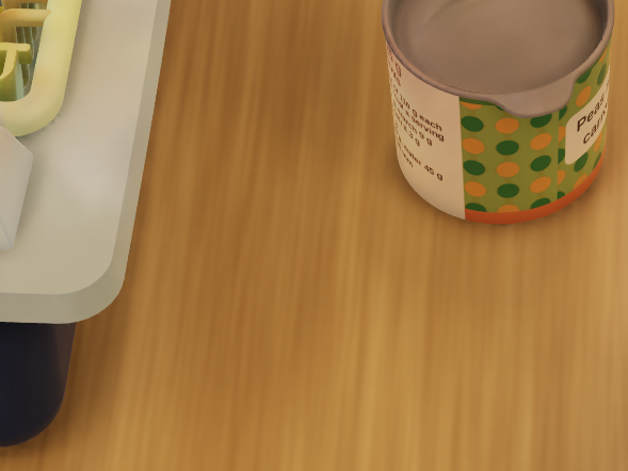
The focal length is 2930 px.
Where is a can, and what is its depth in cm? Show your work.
Pixel: (472, 96)
Endpoints: (389, 75), (608, 75)
Size in the image = 608 - 389 = 219 px
True size ≈ 6.0 cm
Distance from the camera = focal length × true size / size in the image = 2930 × 6.0 / 219 = 80.3 cm
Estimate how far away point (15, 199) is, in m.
0.72
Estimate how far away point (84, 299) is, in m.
0.71
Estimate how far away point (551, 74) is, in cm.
79.8
